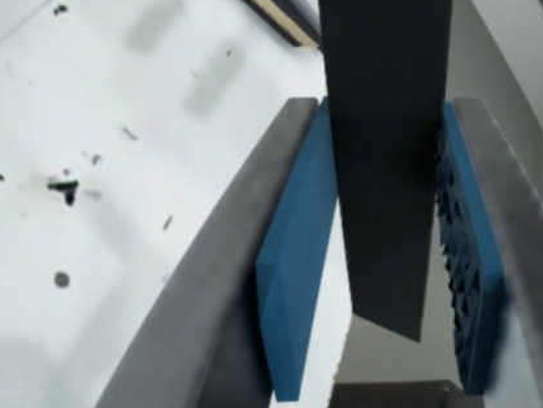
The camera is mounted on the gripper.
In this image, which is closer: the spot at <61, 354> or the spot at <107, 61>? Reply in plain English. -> I'd say the spot at <61, 354>.
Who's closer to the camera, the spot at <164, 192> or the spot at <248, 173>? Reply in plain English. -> The spot at <248, 173>, it seems.
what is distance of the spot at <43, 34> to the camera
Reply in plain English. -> Roughly 9.5 inches from the viewpoint.
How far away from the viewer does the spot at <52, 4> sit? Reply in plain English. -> Somewhere near 9.8 inches.
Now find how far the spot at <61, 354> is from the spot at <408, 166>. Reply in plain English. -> Around 7.5 inches.
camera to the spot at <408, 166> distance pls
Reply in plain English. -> 3.6 inches from the camera.
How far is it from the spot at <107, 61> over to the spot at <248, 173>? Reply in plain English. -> Roughly 9.1 inches.
